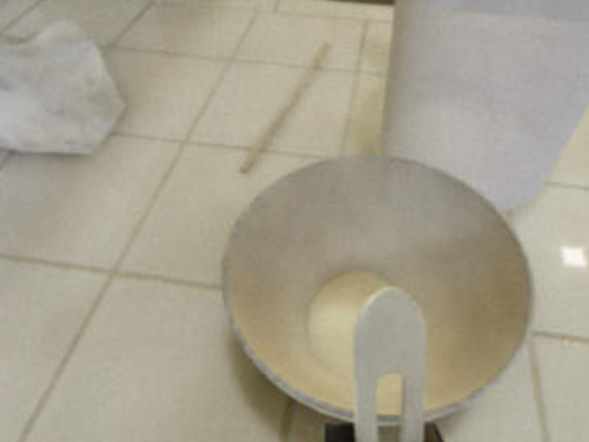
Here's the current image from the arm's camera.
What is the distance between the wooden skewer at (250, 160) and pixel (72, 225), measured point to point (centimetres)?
approx. 11.4 cm
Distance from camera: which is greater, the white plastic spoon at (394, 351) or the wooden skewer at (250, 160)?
the wooden skewer
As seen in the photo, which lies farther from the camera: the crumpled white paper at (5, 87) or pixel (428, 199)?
the crumpled white paper at (5, 87)
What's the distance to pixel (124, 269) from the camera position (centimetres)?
approx. 26.3 cm
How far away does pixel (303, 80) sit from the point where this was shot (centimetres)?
approx. 36.6 cm
